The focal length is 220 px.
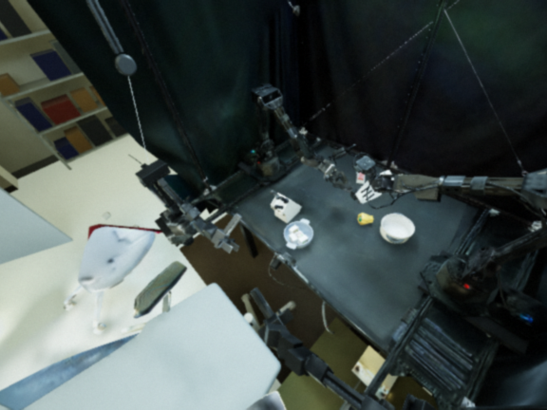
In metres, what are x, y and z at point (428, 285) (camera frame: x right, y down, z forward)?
(0.511, 0.265, 0.750)

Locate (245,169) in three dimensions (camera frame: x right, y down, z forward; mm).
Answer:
(-160, -204, 1289)

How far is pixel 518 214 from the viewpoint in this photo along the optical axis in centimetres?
90.6

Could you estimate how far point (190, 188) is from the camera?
120.8 cm

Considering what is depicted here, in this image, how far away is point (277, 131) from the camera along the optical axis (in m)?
1.357

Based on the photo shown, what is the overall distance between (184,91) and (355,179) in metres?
0.888

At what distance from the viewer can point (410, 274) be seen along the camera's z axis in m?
0.818

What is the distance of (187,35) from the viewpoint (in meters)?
0.803

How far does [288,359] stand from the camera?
1.443ft

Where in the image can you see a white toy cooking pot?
(390,228)

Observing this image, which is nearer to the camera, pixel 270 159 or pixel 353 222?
pixel 353 222

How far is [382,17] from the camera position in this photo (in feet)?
2.791

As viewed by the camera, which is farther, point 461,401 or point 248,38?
point 248,38

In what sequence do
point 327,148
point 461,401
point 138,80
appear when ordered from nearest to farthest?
point 461,401 → point 138,80 → point 327,148

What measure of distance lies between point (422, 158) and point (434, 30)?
492mm

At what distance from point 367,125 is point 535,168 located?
24.28 inches

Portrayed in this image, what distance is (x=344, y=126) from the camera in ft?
4.121

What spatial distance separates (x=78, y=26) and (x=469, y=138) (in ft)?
4.431
